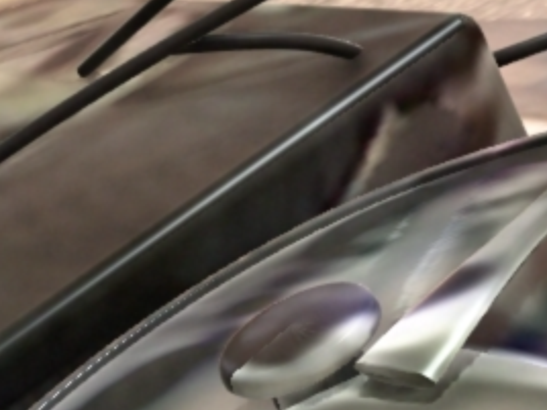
Estimate the distance from the camera to point 119,98. 83.0 centimetres
Estimate the distance from the camera to point 158,351. 59.6 centimetres
Estimate the distance from the camera to point 225,211. 70.4 centimetres
